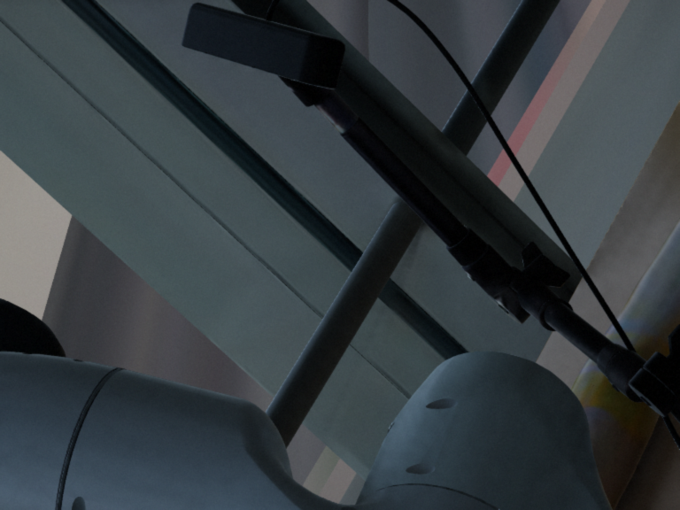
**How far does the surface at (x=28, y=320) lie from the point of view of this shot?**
1.48 metres.

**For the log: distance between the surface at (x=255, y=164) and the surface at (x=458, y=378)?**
1.30 metres.

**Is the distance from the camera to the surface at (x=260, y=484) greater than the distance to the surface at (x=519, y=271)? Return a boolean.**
False

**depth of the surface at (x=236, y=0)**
2.46 metres.

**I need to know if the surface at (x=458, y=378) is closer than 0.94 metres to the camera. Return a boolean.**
False

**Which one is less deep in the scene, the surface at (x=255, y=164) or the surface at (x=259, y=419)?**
The surface at (x=259, y=419).

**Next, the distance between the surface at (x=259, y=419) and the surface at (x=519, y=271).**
0.56 metres.

